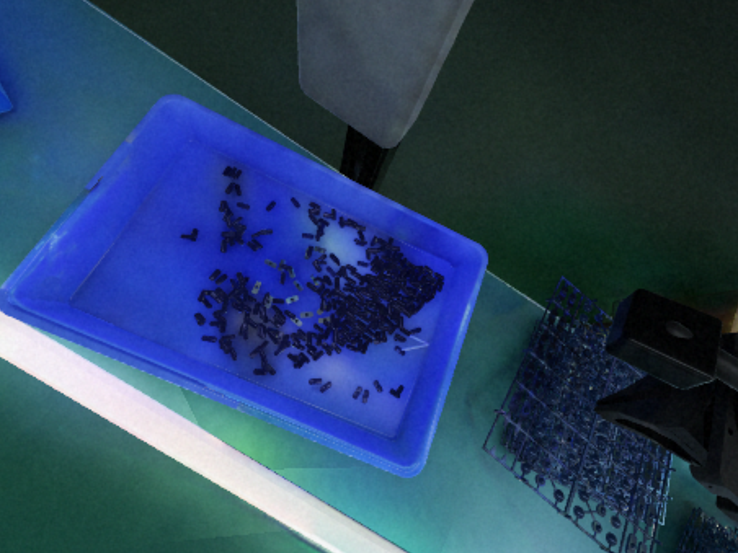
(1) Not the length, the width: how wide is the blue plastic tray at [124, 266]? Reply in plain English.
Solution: That'd be about 11.7 inches.
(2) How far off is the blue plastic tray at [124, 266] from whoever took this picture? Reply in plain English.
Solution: 14.3 inches or so.
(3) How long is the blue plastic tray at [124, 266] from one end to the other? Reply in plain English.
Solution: I make the blue plastic tray at [124, 266] about 18.5 inches.
